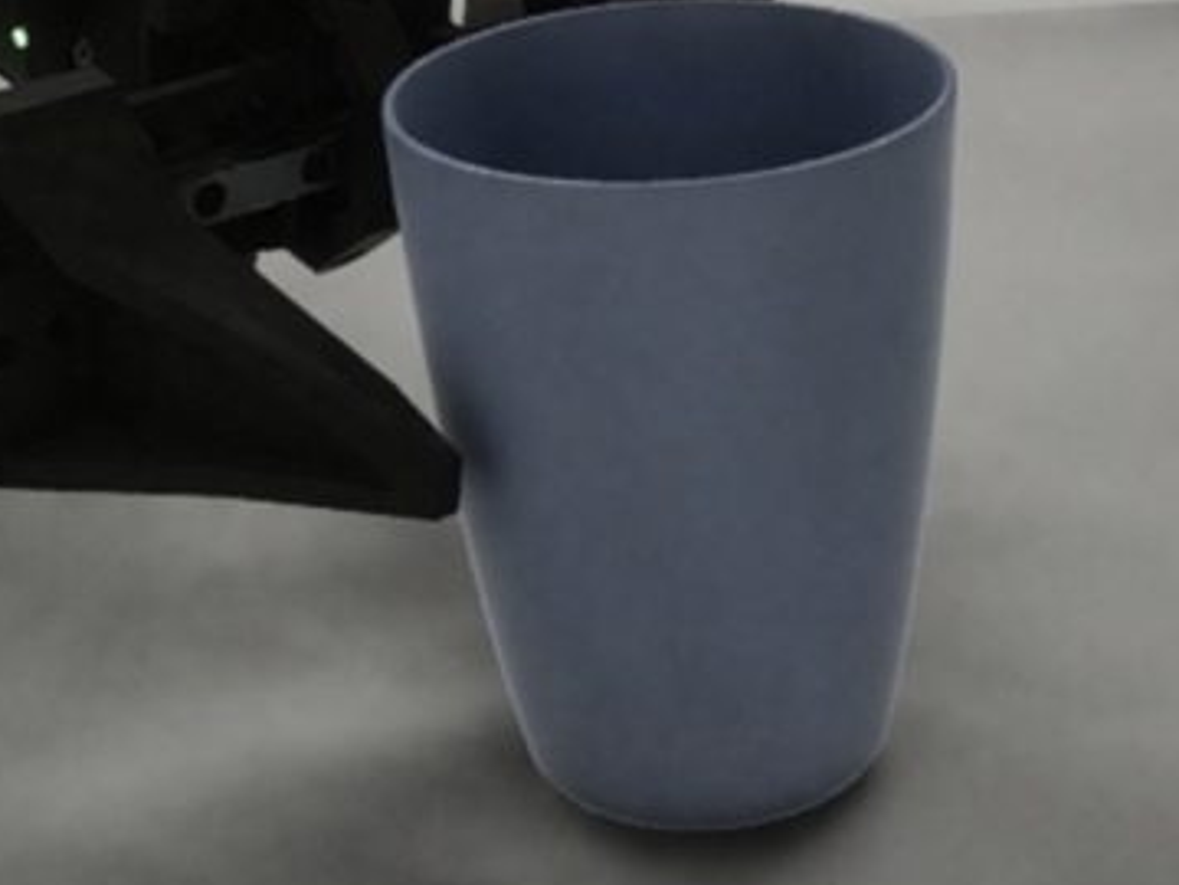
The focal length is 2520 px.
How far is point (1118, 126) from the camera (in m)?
0.62
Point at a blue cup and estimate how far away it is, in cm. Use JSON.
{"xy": [764, 267], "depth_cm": 31.3}
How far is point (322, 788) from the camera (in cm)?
37.9
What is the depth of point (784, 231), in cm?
31.2
